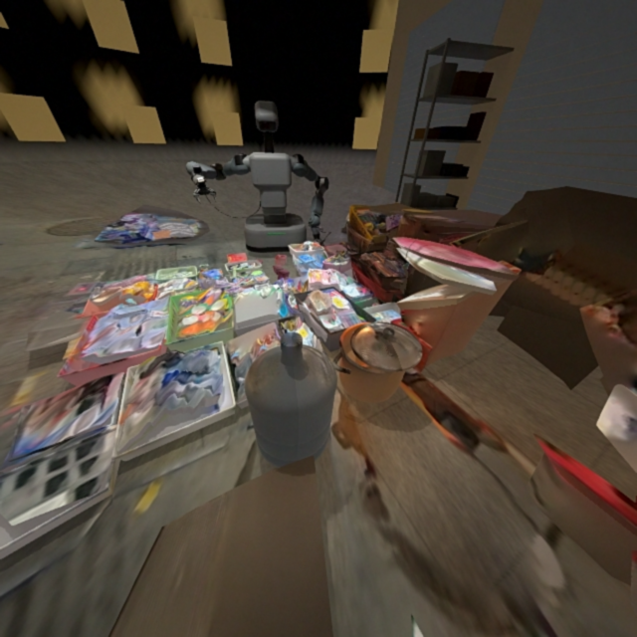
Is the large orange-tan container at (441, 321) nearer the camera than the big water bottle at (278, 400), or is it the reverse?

The big water bottle

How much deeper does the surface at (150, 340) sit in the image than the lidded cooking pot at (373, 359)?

0.261 m

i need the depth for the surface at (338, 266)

1.672 m

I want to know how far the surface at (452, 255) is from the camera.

1.016 m

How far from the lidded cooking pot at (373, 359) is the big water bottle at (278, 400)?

0.391 m

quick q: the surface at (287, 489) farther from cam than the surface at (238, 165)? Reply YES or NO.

NO

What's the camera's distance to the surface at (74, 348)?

1.044 m

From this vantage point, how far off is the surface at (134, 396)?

0.909 m

